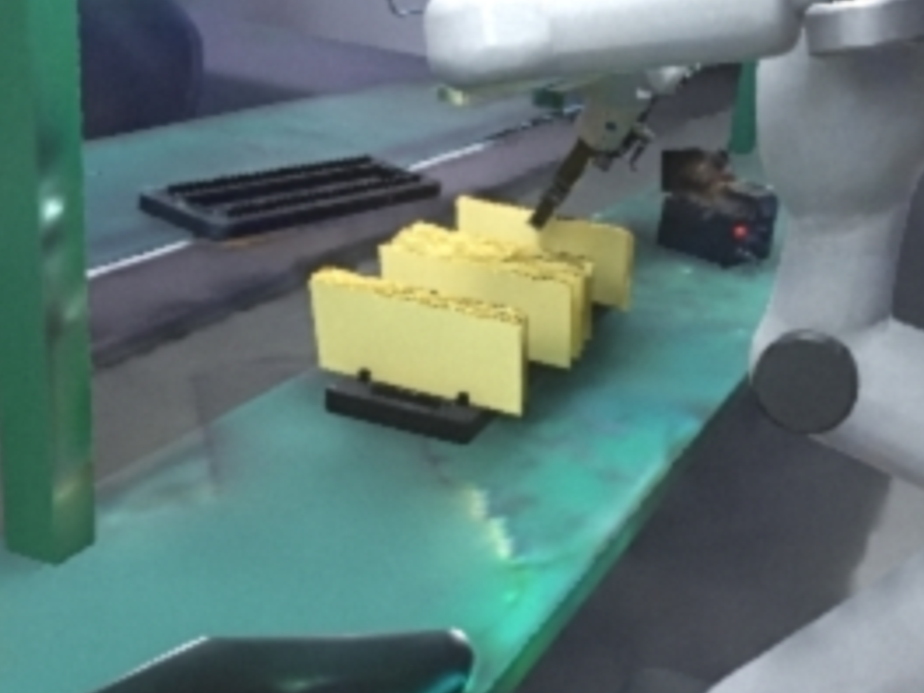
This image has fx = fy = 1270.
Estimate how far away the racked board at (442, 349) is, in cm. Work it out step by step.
True span ~ 21.6 cm
Opposite edges: (315, 320), (521, 368)
Span in pixels = sqrt((521 - 315)**2 + (368 - 320)**2) = 212 px
Distance from the camera = focal length * true span / span in pixels = 1270 * 21.6 / 212 = 129.4 cm
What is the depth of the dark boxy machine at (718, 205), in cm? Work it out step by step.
True span ~ 18.1 cm
Opposite edges: (716, 262), (722, 147)
Span in pixels = sqrt((722 - 716)**2 + (262 - 147)**2) = 115 px
Distance from the camera = focal length * true span / span in pixels = 1270 * 18.1 / 115 = 199.9 cm
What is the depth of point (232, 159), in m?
2.089
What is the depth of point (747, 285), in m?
1.845
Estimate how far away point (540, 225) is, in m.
1.483
